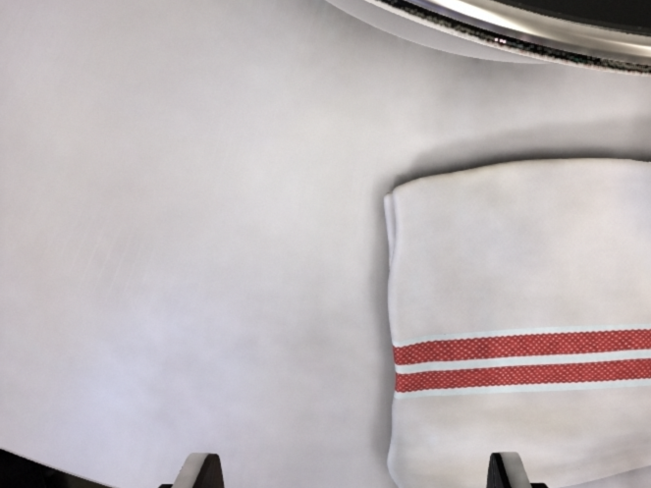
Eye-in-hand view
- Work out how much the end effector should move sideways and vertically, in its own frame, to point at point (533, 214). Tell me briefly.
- You'd move 6.6 cm to the right and 4.9 cm up.
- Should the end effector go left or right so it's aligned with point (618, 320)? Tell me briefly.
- Right, as far as I can tell.
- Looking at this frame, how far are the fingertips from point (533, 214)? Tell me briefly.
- Looks like 10.2 cm.
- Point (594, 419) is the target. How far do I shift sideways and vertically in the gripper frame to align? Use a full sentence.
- It's 10.4 cm to the right and 4.9 cm down in the gripper's frame.
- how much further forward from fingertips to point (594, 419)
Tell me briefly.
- About 5.8 cm.
